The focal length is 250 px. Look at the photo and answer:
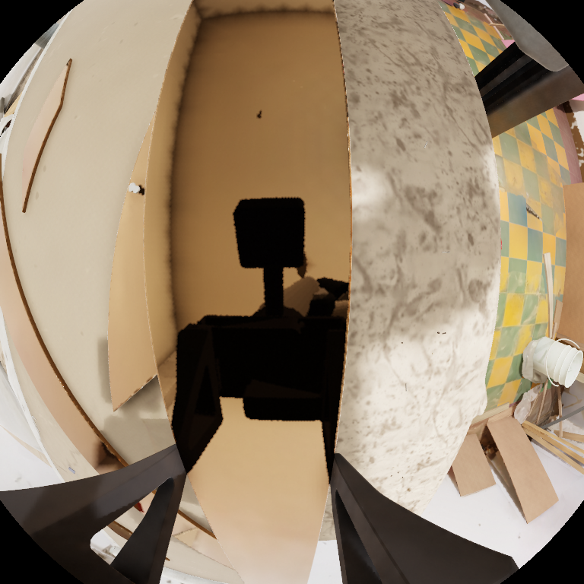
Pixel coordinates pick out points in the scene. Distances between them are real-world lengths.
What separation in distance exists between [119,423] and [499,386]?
1866mm

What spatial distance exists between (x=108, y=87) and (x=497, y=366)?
1831 millimetres

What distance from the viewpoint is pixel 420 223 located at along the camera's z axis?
0.590 ft

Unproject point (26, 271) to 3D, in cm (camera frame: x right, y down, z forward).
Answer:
(-22.4, -1.7, 12.2)

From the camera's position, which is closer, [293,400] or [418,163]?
[293,400]

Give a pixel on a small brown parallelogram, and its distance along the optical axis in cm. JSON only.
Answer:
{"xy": [25, 206], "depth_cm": 11.1}

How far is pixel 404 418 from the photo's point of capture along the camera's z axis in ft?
0.68

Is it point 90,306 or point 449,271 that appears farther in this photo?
point 449,271

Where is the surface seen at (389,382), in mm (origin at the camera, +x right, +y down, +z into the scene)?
(88, 82, 200)

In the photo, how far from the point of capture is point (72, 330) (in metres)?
0.13

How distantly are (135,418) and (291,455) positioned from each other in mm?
132

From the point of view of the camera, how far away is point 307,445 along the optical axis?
0.238 ft

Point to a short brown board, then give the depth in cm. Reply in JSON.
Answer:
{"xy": [470, 470], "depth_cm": 94.7}

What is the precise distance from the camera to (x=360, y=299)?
189mm

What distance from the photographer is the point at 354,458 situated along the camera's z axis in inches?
8.45

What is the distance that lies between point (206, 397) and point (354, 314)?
0.474 ft

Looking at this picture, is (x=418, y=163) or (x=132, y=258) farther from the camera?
(x=418, y=163)

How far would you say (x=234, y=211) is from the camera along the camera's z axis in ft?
0.20

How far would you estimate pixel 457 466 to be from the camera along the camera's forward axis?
98.8 cm

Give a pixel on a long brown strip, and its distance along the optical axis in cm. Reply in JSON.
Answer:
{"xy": [39, 362], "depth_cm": 12.8}
